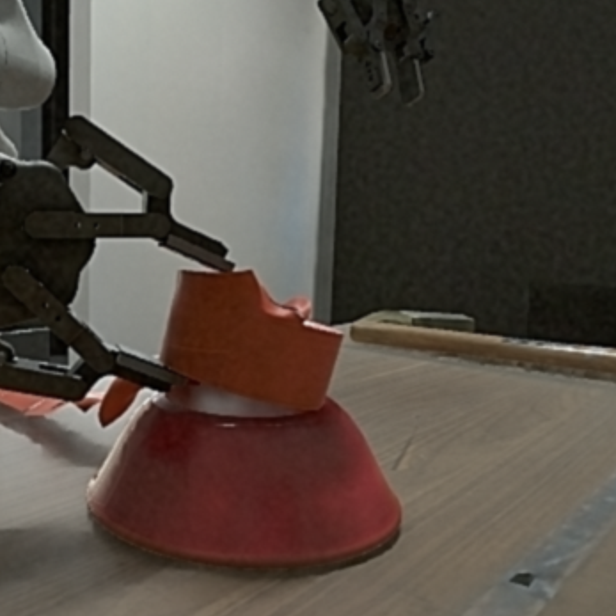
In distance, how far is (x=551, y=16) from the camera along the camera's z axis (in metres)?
2.056

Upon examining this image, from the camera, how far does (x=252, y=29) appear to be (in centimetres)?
204.7

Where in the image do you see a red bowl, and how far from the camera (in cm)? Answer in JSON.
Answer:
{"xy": [236, 503], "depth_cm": 31.4}

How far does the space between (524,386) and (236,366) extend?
45.8 cm

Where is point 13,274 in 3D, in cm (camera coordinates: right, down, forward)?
(-13.4, -1.5, 30.7)

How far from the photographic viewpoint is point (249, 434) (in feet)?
1.082

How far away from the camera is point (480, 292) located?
7.376ft

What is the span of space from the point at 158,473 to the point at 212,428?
3.2 cm

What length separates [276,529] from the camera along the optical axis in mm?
314

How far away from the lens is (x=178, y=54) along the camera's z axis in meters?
1.813

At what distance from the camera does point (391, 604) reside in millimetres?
295

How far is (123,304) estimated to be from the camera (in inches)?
68.48

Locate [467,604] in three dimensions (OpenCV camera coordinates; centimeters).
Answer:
(5.9, 11.6, 30.2)

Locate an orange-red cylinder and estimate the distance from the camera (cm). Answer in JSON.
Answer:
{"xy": [299, 364], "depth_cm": 34.0}

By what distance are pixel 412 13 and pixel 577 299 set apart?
1.543 m

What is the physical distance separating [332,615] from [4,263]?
8.04 inches

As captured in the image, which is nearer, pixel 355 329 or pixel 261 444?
pixel 261 444
